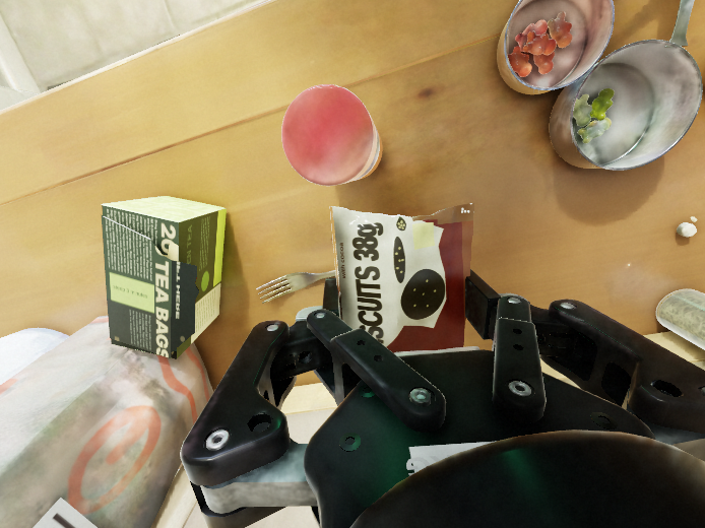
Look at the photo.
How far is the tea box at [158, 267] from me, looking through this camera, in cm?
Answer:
Approximately 25.9 cm
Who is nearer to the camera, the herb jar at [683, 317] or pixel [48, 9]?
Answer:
The herb jar at [683, 317]
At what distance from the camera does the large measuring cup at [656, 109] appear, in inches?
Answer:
Approximately 9.7 in
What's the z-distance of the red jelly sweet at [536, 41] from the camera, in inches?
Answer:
Approximately 9.1 in
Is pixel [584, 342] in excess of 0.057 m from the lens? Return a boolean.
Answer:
True
